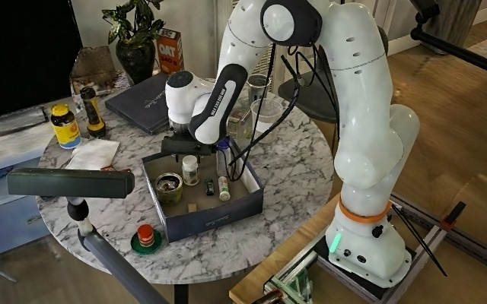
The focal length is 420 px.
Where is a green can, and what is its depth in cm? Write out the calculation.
Location: (176, 193)
Opposite edges: (167, 173), (169, 204)
Apparent span = √((169 - 167)² + (204 - 173)²) = 31 px
Actual span ≈ 10.1 cm
Distance from the camera = focal length × actual span / apparent span = 420 × 10.1 / 31 = 136.8 cm
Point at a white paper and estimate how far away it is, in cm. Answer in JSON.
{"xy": [87, 154], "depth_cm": 152.1}
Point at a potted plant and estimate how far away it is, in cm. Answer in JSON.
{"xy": [139, 50], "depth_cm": 189.5}
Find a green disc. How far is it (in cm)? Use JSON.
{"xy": [141, 251], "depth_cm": 122.0}
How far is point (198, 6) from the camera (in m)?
2.39
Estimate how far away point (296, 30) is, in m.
0.78
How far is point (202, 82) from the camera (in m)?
1.11
